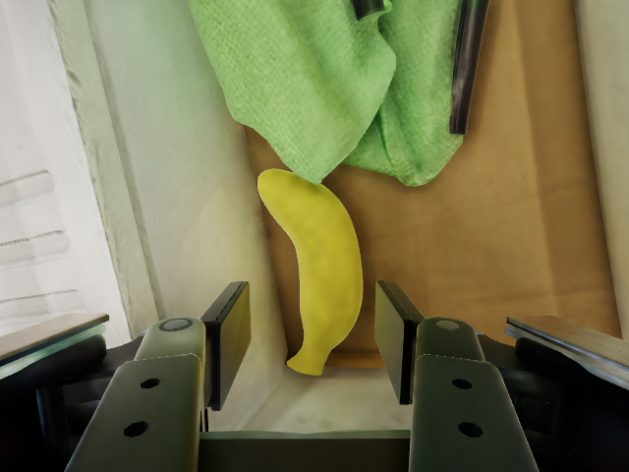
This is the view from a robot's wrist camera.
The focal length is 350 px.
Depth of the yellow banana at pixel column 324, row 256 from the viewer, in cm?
14.8 cm
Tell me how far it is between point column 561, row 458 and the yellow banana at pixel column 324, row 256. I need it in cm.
9.8 cm
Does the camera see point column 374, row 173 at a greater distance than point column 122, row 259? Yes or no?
Yes
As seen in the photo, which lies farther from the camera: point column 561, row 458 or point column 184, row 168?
Point column 184, row 168
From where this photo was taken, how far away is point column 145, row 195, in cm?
12.0 cm
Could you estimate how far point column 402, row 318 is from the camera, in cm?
8.5 cm
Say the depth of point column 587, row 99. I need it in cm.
13.0 cm
